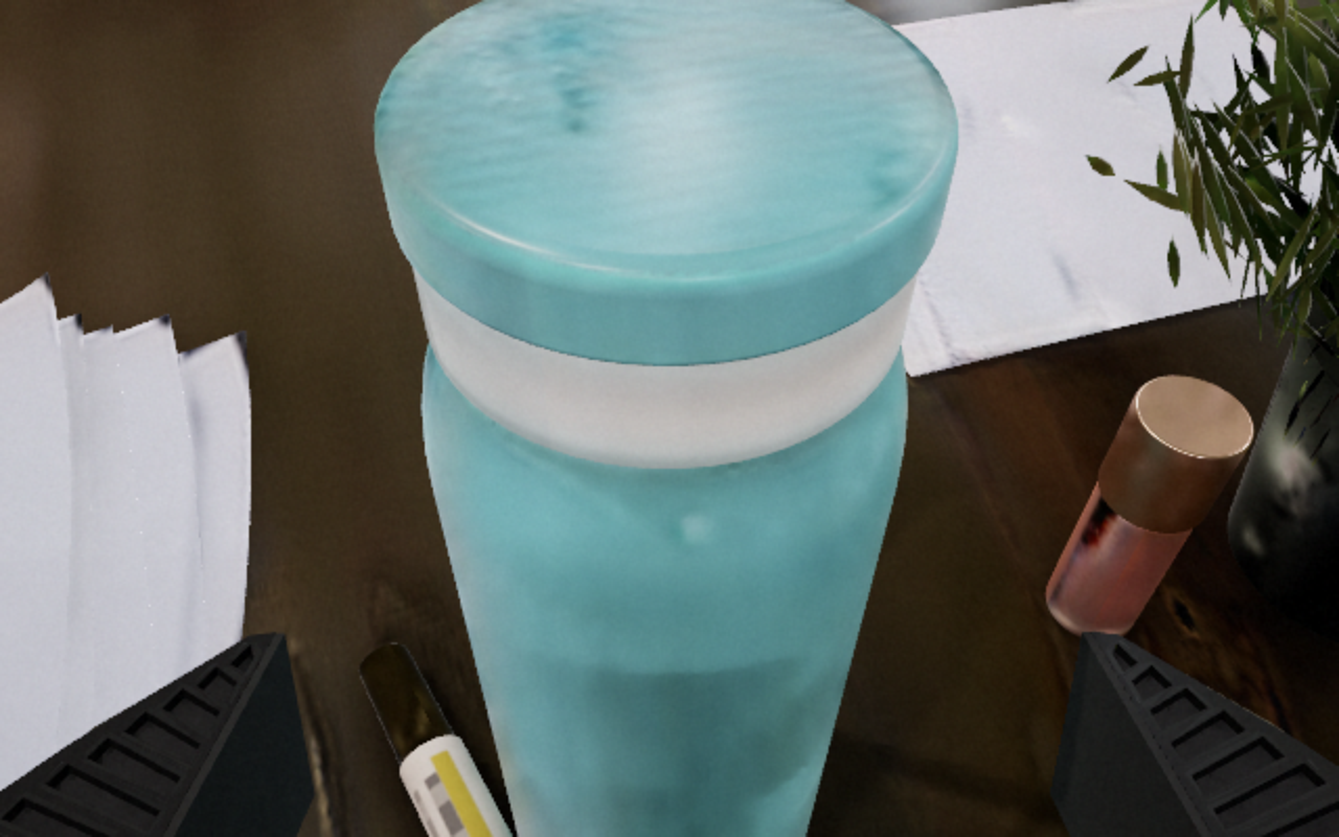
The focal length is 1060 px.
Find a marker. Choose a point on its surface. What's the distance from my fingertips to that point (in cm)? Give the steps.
Where the fingertips would meet: pixel (680, 615), depth ≈ 16.1 cm
Marker: pixel (440, 792), depth ≈ 24.8 cm
Forward = object depth - fingertip depth = 24.8 - 16.1 = 8.7 cm
Right of the fingertips ≈ -5.5 cm
Down from the fingertips ≈ 5.7 cm
Distance = sqrt(forward^2 + right^2 + down^2) = sqrt(8.7^2 + (-5.5)^2 + 5.7^2) = 11.8 cm
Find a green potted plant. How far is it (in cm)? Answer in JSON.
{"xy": [1291, 469], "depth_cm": 27.6}
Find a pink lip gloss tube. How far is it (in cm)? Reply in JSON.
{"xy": [1105, 551], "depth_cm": 27.2}
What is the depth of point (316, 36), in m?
0.522
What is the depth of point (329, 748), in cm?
27.2
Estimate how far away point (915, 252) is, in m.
0.109
